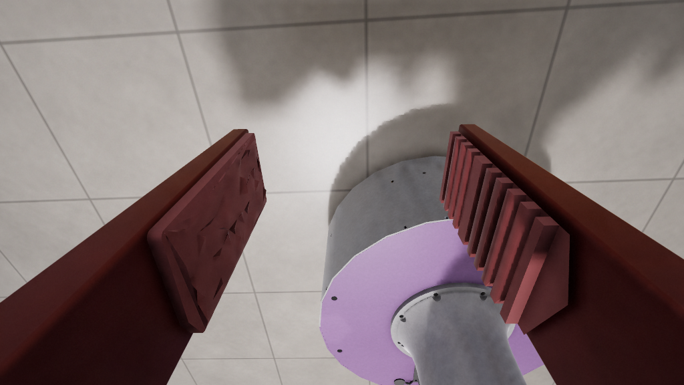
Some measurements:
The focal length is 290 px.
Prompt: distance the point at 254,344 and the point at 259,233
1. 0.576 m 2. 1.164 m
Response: 1.

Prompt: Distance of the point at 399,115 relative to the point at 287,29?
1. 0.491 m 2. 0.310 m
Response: 2.

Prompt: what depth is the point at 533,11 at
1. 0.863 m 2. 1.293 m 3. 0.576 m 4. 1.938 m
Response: 3.

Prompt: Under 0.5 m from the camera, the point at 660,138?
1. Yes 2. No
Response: 2.

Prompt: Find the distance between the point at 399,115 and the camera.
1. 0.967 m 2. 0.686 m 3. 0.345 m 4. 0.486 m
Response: 2.

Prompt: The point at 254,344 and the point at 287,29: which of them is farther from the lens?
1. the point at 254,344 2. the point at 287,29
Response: 1.

